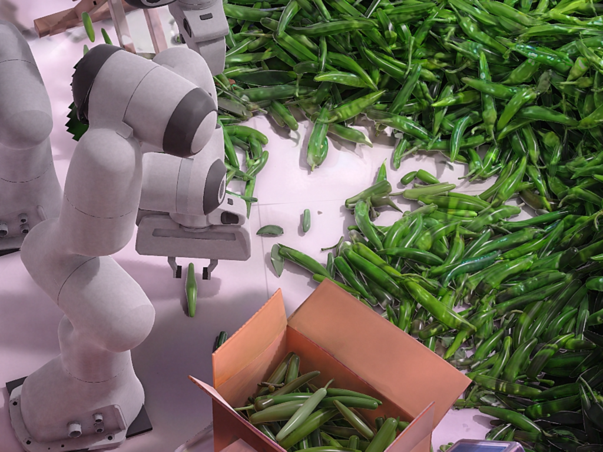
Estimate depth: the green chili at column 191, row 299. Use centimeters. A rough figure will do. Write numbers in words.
three hundred centimetres
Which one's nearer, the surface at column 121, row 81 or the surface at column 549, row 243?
the surface at column 121, row 81
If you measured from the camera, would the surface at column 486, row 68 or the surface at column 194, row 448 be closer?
the surface at column 194, row 448
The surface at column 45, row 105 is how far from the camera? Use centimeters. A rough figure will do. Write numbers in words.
two hundred eighty-one centimetres
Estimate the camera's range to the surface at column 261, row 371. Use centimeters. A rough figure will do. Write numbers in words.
two hundred sixty-four centimetres
